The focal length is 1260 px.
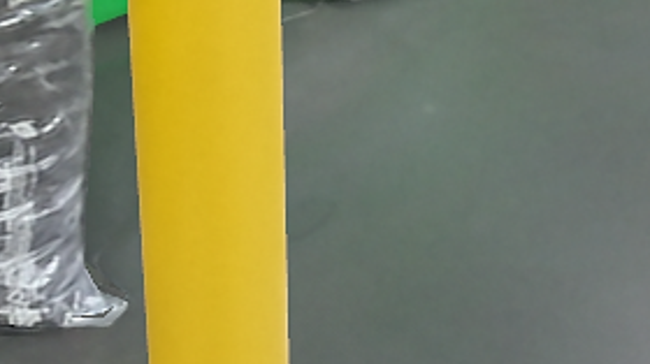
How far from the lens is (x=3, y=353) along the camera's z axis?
49.6 centimetres

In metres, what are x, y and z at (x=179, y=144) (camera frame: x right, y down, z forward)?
(-0.009, -0.002, 0.081)

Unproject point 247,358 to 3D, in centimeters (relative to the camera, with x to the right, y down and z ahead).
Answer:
(-0.5, 1.2, 8.6)

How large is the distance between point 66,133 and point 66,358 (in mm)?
94

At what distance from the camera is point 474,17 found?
0.726 meters

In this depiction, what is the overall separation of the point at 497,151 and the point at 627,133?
7.0cm

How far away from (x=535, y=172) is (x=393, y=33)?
0.141 m

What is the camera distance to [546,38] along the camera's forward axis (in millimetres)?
710

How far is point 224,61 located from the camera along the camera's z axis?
0.079 m

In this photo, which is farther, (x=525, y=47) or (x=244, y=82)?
(x=525, y=47)

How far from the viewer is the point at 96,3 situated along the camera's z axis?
0.687m

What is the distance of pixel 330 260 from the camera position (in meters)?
0.550

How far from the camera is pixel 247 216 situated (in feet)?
0.273

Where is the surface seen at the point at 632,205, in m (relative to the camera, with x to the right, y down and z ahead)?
(0.141, 0.011, 0.592)

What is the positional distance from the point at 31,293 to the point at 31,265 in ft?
0.037

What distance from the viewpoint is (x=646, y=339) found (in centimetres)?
52.1

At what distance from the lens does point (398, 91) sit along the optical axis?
66.0 centimetres

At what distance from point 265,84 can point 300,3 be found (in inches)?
25.86

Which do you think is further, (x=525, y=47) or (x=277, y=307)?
(x=525, y=47)

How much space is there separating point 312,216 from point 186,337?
19.23 inches
